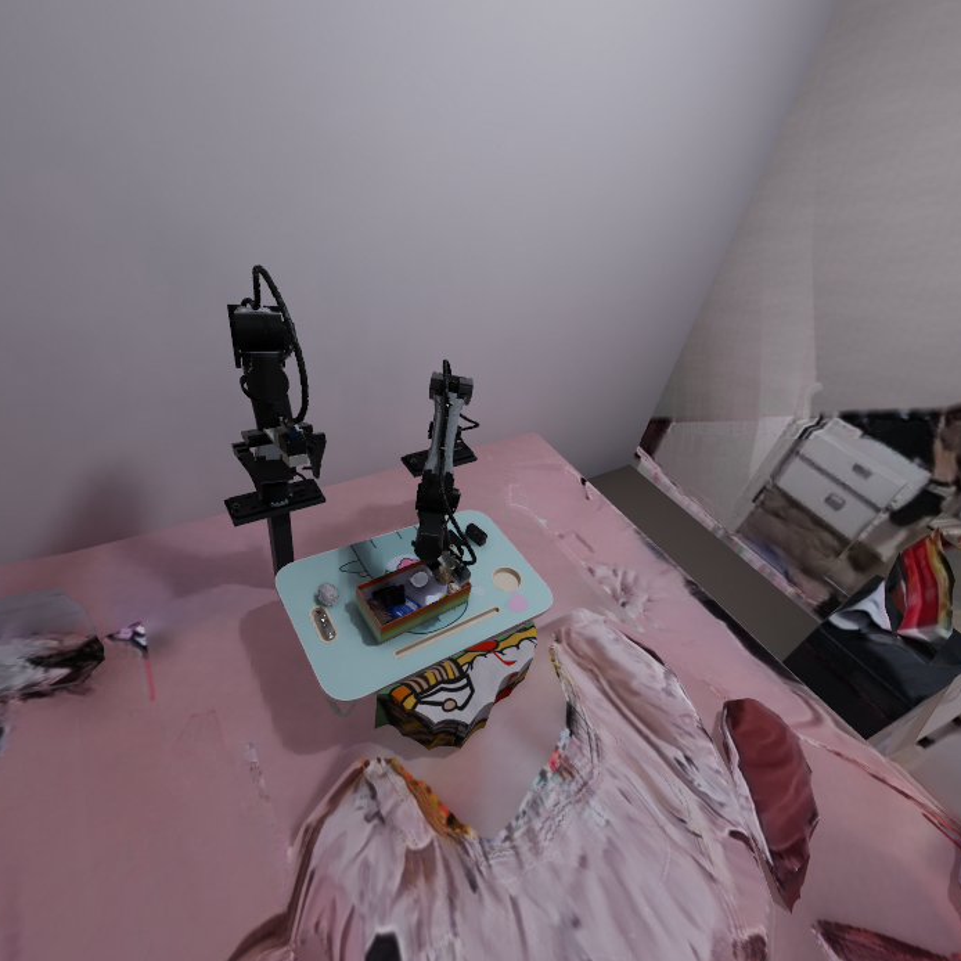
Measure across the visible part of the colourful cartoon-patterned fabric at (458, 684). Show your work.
Physical size: about 15.9 cm
Opposite edges: (446, 659), (479, 728)
Size in pixels = sqrt((479 - 446)^2 + (728 - 659)^2) = 76 px
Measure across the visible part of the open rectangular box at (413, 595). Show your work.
Physical size: about 14.3 cm
Opposite edges: (400, 567), (426, 621)
Size in pixels = sqrt((426 - 400)^2 + (621 - 567)^2) = 60 px
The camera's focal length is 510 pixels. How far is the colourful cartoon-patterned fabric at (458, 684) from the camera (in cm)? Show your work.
Distance = focal length * physical size / size in pixels = 510 * 15.9 / 76 = 106.7 cm
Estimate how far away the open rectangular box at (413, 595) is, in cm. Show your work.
Distance = focal length * physical size / size in pixels = 510 * 14.3 / 60 = 121.5 cm
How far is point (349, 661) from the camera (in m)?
1.094
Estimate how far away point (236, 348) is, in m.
0.785
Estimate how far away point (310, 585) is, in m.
1.216
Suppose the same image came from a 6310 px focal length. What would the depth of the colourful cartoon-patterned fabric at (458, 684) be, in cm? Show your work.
Distance = focal length * physical size / size in pixels = 6310 * 15.9 / 76 = 1320.1 cm
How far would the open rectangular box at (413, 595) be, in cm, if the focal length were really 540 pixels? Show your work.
Distance = focal length * physical size / size in pixels = 540 * 14.3 / 60 = 128.7 cm
